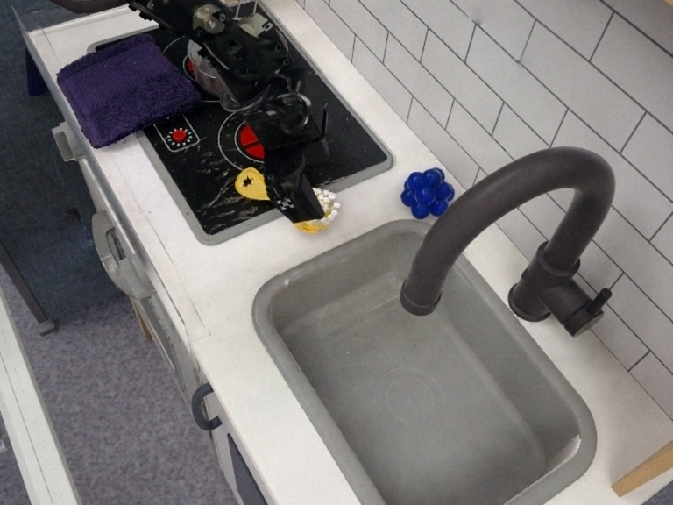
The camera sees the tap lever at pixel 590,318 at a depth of 0.462 metres.
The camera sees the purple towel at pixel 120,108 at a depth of 0.586 metres.
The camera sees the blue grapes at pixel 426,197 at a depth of 0.549 metres.
